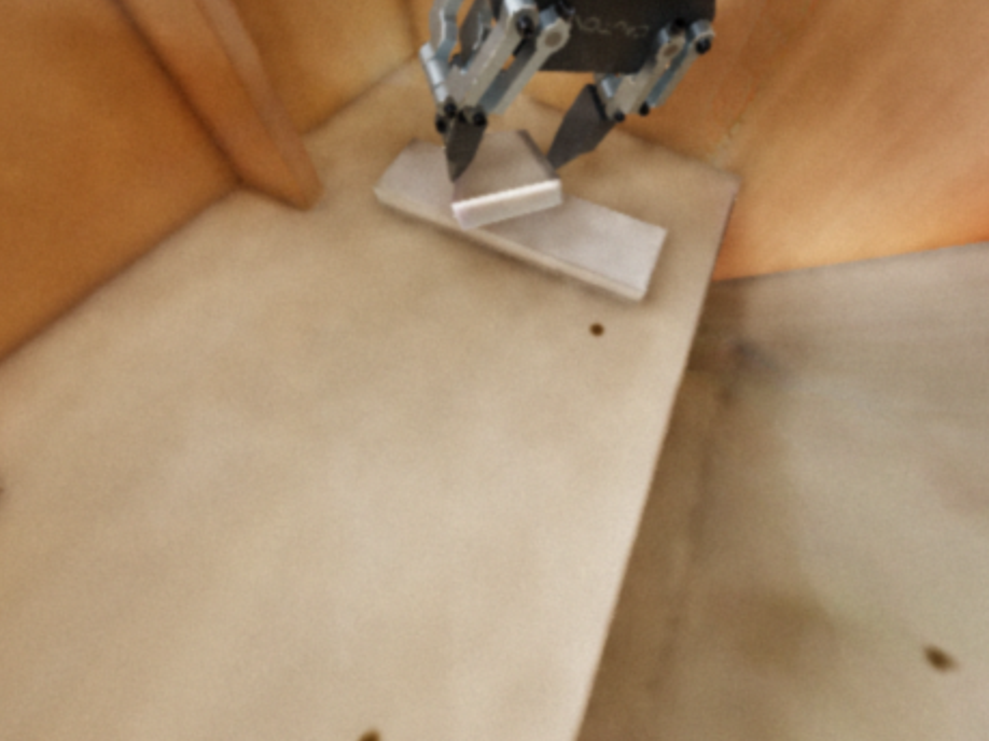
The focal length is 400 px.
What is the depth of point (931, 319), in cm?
26.9
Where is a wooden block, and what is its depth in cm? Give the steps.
Position in the image: (518, 171)
Edges: (454, 187), (549, 162)
Apparent size = √((549 - 454)² + (187 - 162)²) = 98 px
Real size ≈ 5.6 cm
Depth = focal length · real size / apparent size = 400 · 5.6 / 98 = 22.9 cm
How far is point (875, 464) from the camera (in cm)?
23.5
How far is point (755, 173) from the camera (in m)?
0.311
